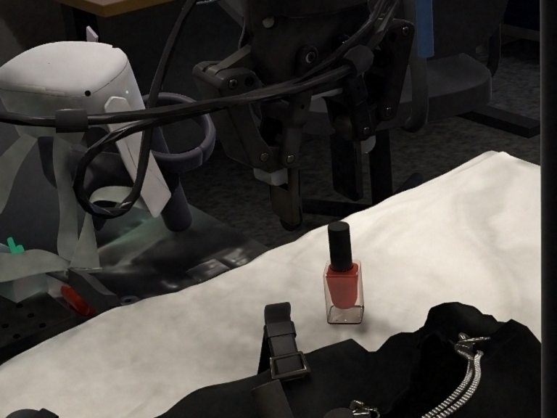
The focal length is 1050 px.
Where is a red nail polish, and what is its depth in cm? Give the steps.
Position in the image: (340, 286)
Endpoints: (324, 293), (362, 290)
Apparent size = sqrt((362 - 324)^2 + (293 - 290)^2) = 38 px
Actual size ≈ 3.0 cm
Depth = focal length * actual size / apparent size = 1050 * 3.0 / 38 = 82.9 cm
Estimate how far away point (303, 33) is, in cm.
56.6
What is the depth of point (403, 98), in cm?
226.4
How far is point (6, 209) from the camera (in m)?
1.288
